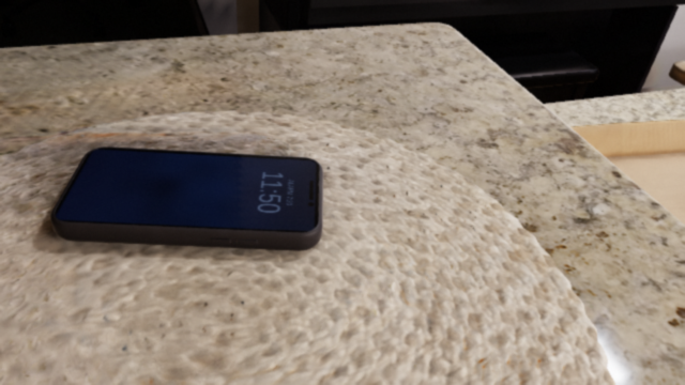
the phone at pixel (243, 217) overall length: 0.144 m.
